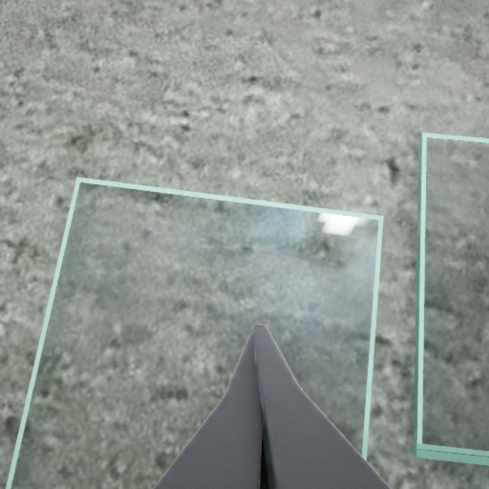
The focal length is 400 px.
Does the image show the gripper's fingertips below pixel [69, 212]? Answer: yes
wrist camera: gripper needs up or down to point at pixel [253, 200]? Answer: up
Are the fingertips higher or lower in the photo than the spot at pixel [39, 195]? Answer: lower
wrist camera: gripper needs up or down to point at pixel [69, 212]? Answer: up
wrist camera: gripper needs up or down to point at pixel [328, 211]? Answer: up
